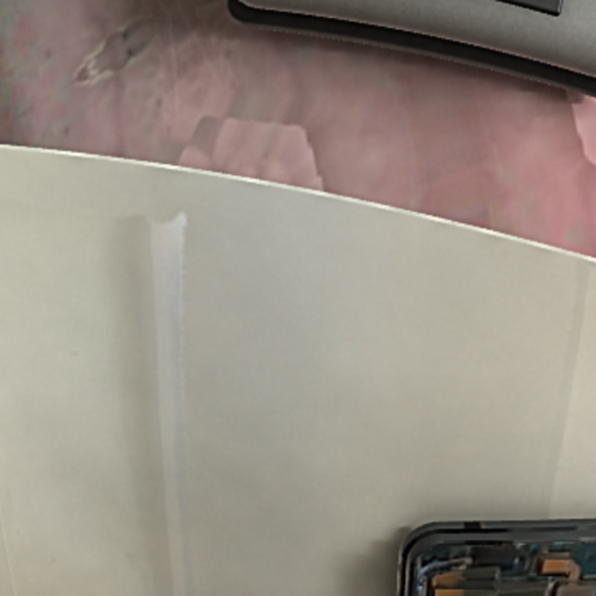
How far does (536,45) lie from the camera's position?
59.6 centimetres

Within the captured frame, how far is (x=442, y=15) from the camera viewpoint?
1.951 feet

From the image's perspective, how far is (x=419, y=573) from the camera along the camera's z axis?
0.399 ft

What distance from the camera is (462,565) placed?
0.119 m

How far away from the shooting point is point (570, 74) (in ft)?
2.183

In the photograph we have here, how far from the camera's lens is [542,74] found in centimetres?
67.7

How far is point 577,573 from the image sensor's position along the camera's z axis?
0.390 ft
